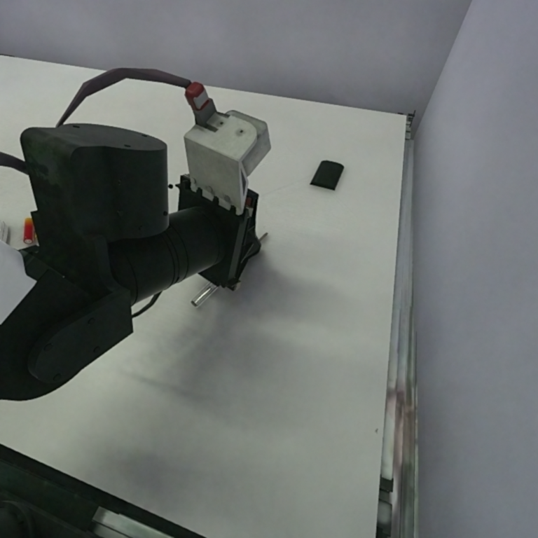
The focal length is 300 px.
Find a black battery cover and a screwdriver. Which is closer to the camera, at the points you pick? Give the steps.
Black battery cover: at (328, 179), depth ≈ 46.0 cm
Screwdriver: at (199, 296), depth ≈ 32.9 cm
Comparison: 32.9 < 46.0
Answer: screwdriver
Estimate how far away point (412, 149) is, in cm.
61.0
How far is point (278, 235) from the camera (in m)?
0.402
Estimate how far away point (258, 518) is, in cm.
22.7
